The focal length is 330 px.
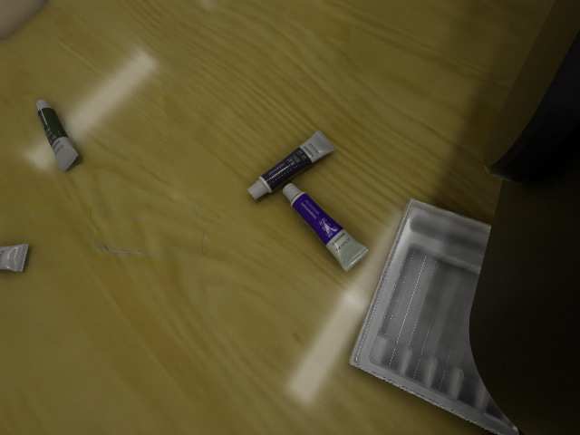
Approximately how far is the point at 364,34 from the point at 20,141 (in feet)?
0.93

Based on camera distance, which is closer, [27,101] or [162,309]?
[162,309]

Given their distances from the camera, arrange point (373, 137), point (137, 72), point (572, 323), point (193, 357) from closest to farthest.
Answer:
point (572, 323) < point (193, 357) < point (373, 137) < point (137, 72)

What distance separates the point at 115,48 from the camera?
0.910 ft

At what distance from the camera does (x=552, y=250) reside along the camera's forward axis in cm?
7.4

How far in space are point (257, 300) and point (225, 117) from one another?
134 millimetres

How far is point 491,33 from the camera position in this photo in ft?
0.76

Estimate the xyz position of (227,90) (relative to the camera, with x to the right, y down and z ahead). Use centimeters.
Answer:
(-4.7, -9.7, 24.9)

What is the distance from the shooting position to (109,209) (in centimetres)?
23.2

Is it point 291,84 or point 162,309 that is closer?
point 162,309

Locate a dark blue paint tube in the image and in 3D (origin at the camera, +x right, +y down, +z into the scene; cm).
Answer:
(314, 152), at (1.6, -4.2, 21.4)

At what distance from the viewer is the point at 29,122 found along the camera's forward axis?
0.872 ft

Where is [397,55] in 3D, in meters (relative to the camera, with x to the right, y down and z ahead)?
(0.078, -0.117, 0.237)

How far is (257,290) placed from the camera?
0.658 feet

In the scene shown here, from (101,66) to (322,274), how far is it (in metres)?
0.25

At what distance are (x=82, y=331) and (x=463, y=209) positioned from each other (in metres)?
0.25

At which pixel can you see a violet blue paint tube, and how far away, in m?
(323, 227), 0.194 m

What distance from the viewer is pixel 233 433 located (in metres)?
0.18

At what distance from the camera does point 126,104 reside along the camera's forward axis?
25.8cm
